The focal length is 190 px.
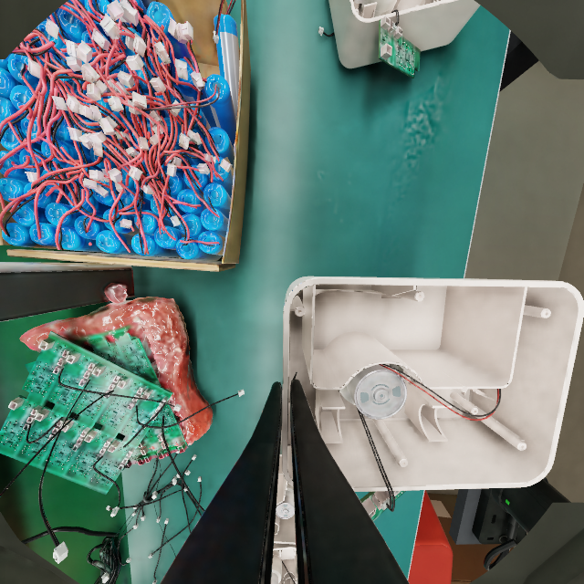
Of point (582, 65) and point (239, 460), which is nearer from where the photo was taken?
point (582, 65)

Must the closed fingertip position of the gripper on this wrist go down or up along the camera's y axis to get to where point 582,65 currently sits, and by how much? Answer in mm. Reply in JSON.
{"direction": "up", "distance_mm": 60}

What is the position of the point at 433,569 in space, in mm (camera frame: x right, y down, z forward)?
(455, 892, 608)

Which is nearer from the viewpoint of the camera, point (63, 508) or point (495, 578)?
point (495, 578)

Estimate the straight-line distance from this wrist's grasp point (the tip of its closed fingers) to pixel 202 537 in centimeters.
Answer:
6.1

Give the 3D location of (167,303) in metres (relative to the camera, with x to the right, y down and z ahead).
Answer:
(-0.133, 0.012, 0.202)

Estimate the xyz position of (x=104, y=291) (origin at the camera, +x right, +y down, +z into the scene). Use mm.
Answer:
(-187, 0, 189)

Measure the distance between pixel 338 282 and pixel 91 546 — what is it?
56.0 centimetres

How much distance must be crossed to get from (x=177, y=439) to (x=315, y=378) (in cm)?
22.4

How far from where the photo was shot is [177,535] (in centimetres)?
27.6

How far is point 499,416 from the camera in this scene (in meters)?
0.106

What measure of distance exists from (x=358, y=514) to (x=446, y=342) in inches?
4.24

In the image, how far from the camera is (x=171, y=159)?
13.4 cm

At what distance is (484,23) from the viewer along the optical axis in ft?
0.648

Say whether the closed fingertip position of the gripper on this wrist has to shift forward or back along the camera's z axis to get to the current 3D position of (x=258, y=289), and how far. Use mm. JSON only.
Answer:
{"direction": "forward", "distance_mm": 133}

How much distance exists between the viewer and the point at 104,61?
12.8cm

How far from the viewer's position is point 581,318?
0.078 m

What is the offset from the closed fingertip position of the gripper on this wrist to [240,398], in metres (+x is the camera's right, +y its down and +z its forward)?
(-0.065, 0.091, 0.153)

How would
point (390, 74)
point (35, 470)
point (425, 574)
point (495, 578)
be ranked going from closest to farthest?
1. point (495, 578)
2. point (390, 74)
3. point (35, 470)
4. point (425, 574)

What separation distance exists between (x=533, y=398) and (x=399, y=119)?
0.267 metres

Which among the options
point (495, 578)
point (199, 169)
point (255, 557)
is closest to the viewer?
point (495, 578)

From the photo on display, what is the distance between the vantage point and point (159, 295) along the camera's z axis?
226 mm

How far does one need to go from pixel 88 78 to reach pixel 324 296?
7.99 inches

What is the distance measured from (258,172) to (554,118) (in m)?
1.510

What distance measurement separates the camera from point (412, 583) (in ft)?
2.026

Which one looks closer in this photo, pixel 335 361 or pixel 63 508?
pixel 335 361

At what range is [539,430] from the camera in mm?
90
